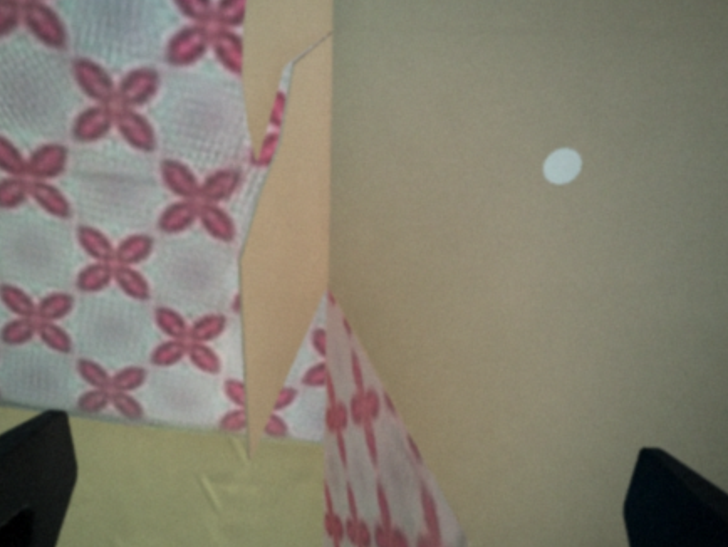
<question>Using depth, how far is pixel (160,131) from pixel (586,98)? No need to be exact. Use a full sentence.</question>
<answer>The estimated distance from pixel (586,98) to pixel (160,131) is 9cm.</answer>
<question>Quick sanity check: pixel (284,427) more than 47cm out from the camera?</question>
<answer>no</answer>
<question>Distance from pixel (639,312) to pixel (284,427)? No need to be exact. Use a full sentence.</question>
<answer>Taking depth into account, pixel (284,427) and pixel (639,312) are 10cm apart.</answer>
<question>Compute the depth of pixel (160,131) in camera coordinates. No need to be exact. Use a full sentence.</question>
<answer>The depth of pixel (160,131) is 15cm.</answer>
